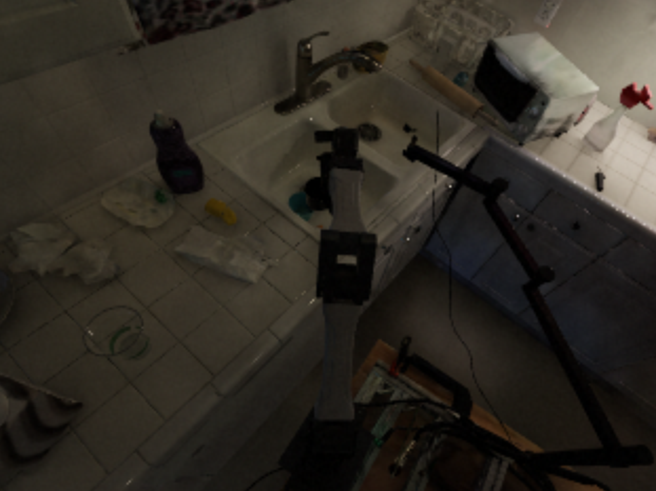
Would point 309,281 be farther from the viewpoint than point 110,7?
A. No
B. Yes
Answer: B.
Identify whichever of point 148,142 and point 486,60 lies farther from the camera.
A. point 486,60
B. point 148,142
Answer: A.
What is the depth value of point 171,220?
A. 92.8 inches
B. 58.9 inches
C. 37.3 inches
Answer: C.
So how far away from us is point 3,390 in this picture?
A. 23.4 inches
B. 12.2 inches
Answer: A.
